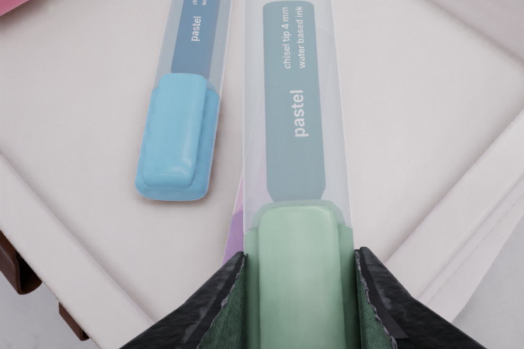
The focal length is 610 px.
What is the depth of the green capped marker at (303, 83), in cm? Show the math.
True size: about 2.4 cm
Edges: (243, 87), (340, 82)
Size in pixels = sqrt((340 - 243)^2 + (87 - 82)^2) = 97 px
Distance = focal length * true size / size in pixels = 610 * 2.4 / 97 = 15.1 cm
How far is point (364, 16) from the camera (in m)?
0.27
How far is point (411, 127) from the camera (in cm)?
23.3
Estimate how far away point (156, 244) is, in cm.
20.5
